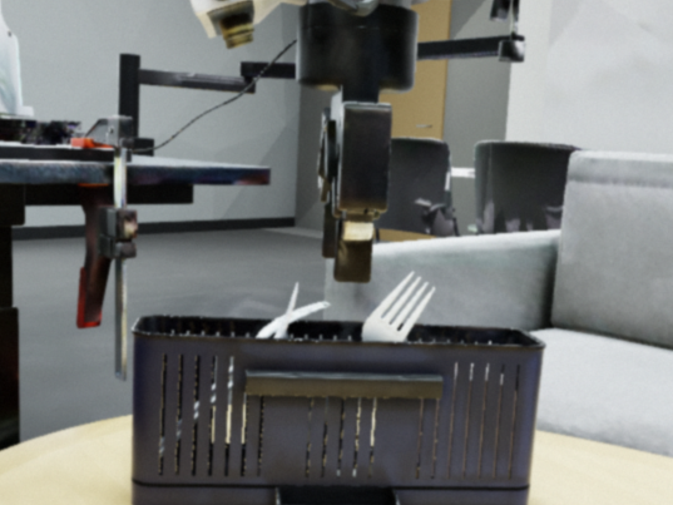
depth of the white fork at (385, 332) ... 50.7 cm
nearest to cam (the spot at (580, 323)|the black slotted basket at (406, 375)) ... the black slotted basket at (406, 375)
nearer to lens (the spot at (163, 323) / the spot at (644, 283)) ... the spot at (163, 323)
the spot at (355, 152) depth value ... 44.8 cm
